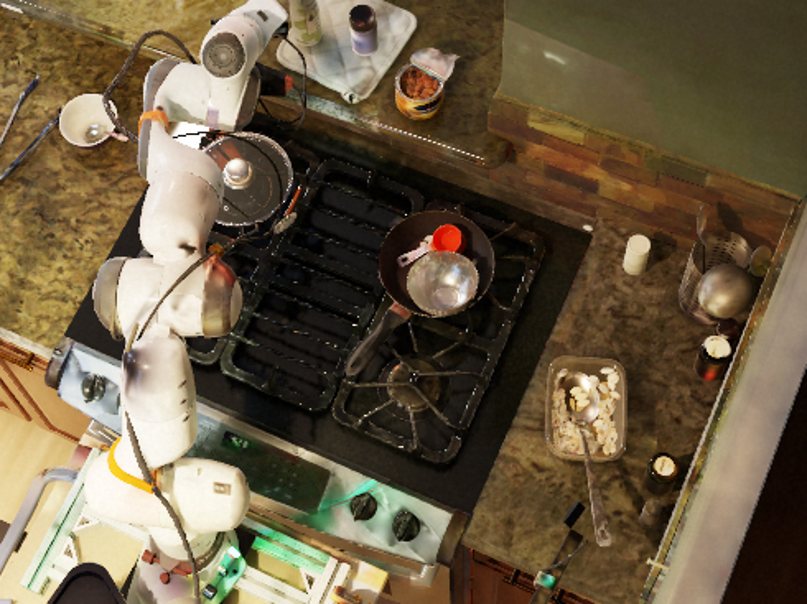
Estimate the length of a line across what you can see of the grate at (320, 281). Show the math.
True size ~ 21.0 cm
Edge pixels: (270, 257), (375, 308)
Apparent size = sqrt((375 - 270)**2 + (308 - 257)**2) = 117 px
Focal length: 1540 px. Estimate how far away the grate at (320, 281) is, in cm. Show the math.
Depth = focal length * true size / apparent size = 1540 * 21.0 / 117 = 276.4 cm
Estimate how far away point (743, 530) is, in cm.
96.0
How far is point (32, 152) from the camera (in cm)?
296.6
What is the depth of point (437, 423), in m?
2.63
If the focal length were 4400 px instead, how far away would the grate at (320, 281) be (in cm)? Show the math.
Depth = focal length * true size / apparent size = 4400 * 21.0 / 117 = 789.7 cm
